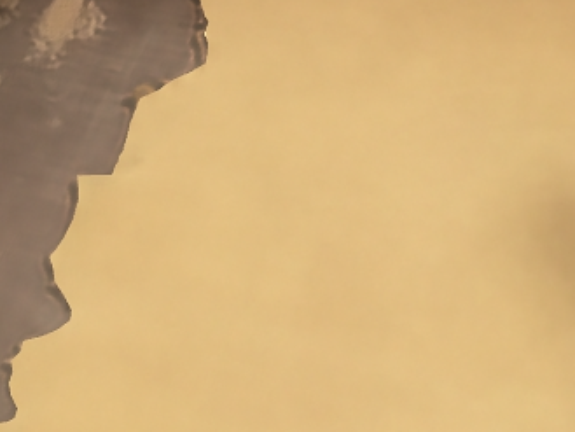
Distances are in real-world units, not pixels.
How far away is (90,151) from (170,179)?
2.6 cm

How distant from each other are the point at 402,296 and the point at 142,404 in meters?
0.07

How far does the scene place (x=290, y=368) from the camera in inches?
8.68

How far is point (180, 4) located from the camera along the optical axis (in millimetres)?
273

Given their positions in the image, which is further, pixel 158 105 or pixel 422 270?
pixel 158 105

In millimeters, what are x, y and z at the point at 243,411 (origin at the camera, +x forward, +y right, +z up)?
(218, -10, -44)

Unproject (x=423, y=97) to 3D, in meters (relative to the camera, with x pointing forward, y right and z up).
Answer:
(0.244, 0.035, 0.031)

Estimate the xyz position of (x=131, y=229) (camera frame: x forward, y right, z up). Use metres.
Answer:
(0.242, -0.039, -0.003)

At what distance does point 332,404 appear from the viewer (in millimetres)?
215

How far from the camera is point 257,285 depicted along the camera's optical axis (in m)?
0.23

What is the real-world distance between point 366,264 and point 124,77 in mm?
89

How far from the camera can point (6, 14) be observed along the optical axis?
0.925 ft

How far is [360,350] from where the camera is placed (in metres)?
0.22

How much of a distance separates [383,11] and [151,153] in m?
0.07

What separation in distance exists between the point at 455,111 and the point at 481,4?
3.4cm

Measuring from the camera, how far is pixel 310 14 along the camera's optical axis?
10.28 inches

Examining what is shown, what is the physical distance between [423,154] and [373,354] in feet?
0.17

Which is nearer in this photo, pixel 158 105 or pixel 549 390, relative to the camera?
pixel 549 390

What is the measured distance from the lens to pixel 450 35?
0.25 metres

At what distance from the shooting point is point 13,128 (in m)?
0.26

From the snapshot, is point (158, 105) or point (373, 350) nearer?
point (373, 350)
